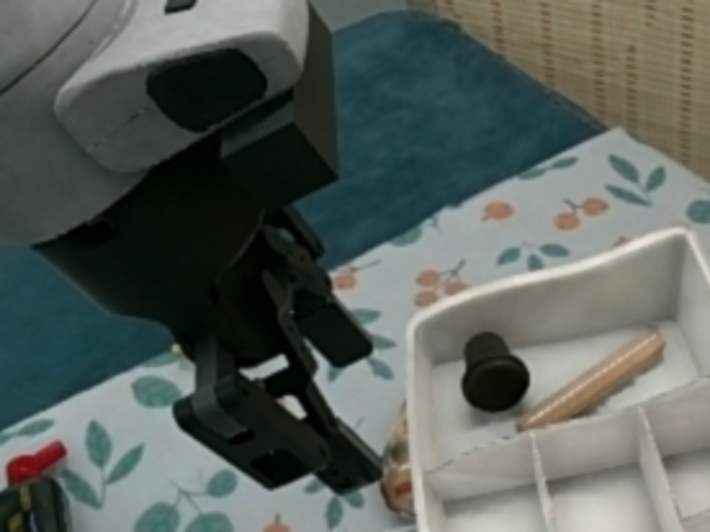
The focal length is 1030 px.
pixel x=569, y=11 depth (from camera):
106 cm.
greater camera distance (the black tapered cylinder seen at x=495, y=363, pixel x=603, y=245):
Pixel x=603, y=245.
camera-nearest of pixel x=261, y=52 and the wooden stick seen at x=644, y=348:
Pixel x=261, y=52.
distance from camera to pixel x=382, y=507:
68 cm.
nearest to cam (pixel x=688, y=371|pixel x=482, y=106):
Pixel x=688, y=371.
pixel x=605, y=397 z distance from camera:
46 cm.
